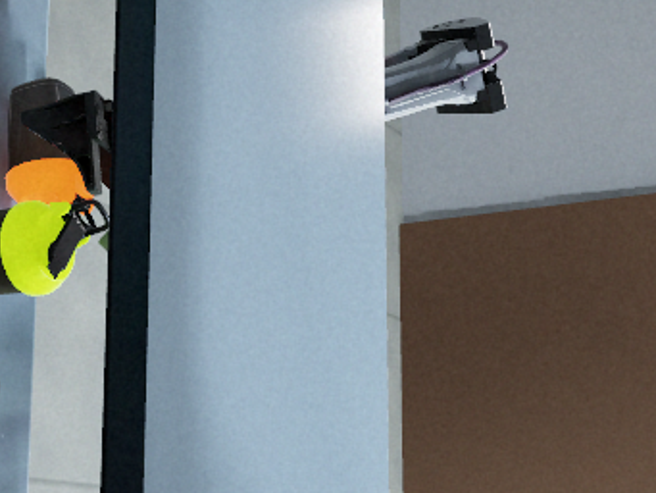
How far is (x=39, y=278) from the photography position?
1.286m

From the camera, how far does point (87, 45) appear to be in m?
3.112

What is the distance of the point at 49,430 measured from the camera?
285.3cm

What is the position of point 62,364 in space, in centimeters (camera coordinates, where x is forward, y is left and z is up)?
(291.5, 53.9, -24.1)

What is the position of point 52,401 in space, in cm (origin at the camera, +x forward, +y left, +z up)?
(287.4, 55.1, -31.1)

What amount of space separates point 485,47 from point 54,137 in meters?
0.442

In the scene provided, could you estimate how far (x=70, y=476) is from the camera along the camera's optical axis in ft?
9.512

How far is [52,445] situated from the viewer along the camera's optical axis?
2.859 m

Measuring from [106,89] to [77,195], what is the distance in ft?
5.888

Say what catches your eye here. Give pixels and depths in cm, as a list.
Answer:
- orange lid shaker bottle [29,99]: 142.8 cm

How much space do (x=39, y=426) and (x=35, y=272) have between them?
161.0 cm

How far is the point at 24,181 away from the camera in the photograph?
1397 mm

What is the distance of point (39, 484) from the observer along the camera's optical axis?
2.808m

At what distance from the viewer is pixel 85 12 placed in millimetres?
3118
